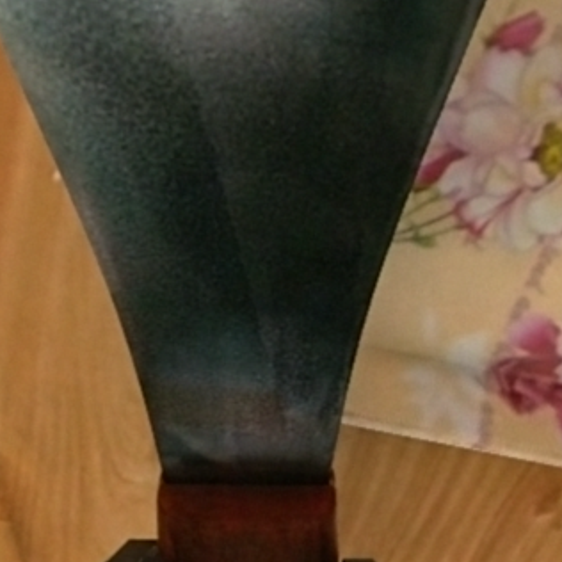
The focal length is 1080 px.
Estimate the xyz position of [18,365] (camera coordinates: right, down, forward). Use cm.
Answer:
(-5.7, 1.8, 23.2)

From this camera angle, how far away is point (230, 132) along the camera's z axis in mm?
108

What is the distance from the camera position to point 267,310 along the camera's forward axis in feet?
0.390

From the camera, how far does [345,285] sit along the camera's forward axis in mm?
117

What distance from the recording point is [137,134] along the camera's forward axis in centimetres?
10.8

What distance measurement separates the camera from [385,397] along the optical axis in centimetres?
21.8

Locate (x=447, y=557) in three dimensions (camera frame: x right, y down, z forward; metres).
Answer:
(0.041, 0.068, 0.262)

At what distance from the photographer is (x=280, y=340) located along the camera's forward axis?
0.397ft

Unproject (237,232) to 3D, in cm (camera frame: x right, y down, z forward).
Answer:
(-0.5, -0.5, 11.4)

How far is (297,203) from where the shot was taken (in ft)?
0.367

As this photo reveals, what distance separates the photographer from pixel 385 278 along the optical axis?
214 mm

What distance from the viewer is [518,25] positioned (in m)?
0.186
